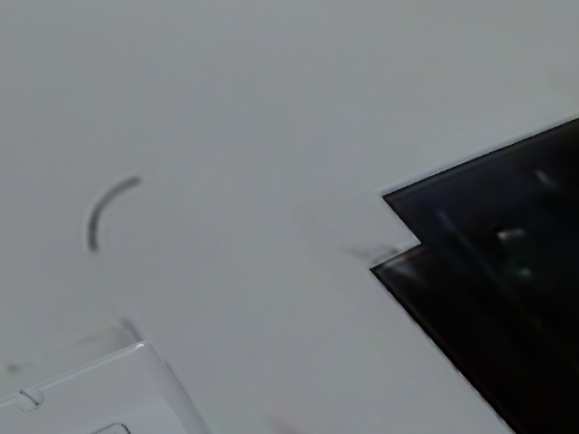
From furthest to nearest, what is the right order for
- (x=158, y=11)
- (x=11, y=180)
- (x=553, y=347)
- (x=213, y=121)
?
(x=158, y=11) > (x=213, y=121) > (x=11, y=180) > (x=553, y=347)

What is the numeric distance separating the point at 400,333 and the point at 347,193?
0.205 feet

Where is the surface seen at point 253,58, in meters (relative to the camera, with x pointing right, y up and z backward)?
(-0.014, 0.062, -0.404)

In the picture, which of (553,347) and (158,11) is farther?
(158,11)

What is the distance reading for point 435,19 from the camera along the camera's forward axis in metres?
0.43

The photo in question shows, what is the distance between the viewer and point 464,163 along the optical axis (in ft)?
1.20

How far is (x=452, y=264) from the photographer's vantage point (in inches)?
12.94

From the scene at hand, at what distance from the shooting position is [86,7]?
423 mm

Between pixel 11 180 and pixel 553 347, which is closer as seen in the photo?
pixel 553 347

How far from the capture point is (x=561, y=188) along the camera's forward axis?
358 millimetres

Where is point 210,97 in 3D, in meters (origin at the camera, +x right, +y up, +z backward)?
(-0.029, 0.044, -0.385)

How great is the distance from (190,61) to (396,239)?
0.12 metres

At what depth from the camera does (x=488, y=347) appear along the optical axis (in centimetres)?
30.5

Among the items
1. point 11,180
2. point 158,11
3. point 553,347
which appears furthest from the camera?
point 158,11

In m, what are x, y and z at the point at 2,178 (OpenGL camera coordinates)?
(-0.093, 0.013, -0.349)

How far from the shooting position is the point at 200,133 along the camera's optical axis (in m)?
0.37

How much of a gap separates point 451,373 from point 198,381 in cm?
7.2

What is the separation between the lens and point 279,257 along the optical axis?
12.92 inches

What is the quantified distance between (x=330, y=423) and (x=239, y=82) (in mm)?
156

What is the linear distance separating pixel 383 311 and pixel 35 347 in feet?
0.33

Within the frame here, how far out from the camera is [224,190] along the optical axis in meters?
0.35

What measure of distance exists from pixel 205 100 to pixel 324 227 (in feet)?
0.25
